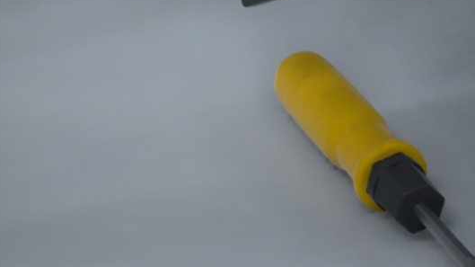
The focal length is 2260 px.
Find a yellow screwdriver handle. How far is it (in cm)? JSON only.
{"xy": [312, 93], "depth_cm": 59.8}
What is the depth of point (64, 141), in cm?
61.6
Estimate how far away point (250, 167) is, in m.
0.60
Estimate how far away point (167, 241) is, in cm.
56.0
